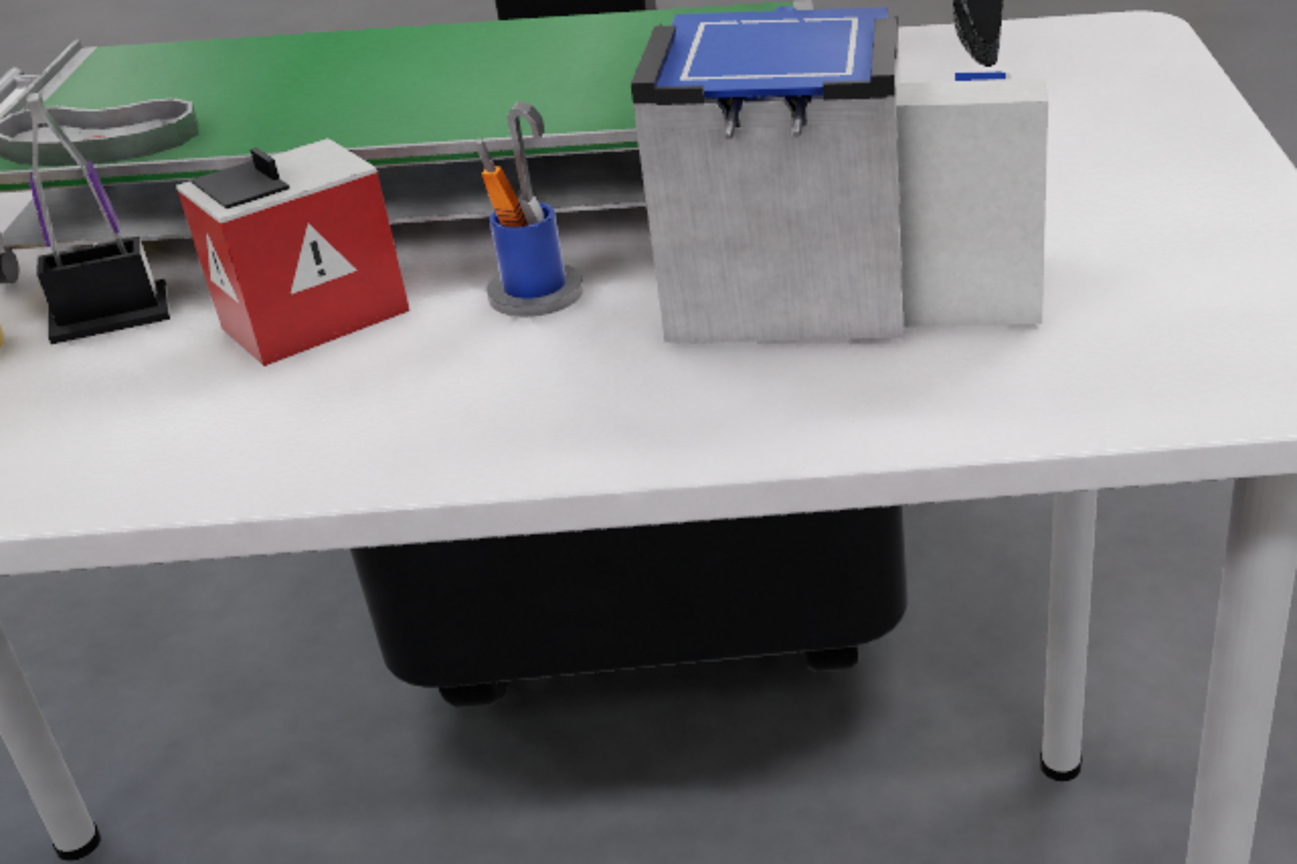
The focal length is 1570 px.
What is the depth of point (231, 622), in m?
1.949
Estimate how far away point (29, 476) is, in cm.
79.5
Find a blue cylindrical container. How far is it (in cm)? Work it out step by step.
Location: (535, 278)
Edge pixels: (523, 226), (539, 315)
Span in the image = √((539 − 523)² + (315 − 226)²) = 90 px
Actual span ≈ 5.1 cm
Distance = focal length × actual span ÷ span in the image = 1570 × 5.1 ÷ 90 = 89.0 cm
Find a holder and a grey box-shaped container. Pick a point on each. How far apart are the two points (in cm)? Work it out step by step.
Holder: at (108, 276), depth ≈ 90.8 cm
Grey box-shaped container: at (731, 217), depth ≈ 82.6 cm
Gap in the image plane ≈ 36.6 cm
Depth gap = 90.8 − 82.6 = 8.2 cm
Distance = √(gap in the image plane² + depth gap²) = √(36.6² + 8.2²) = 37.5 cm
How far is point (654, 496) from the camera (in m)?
0.764
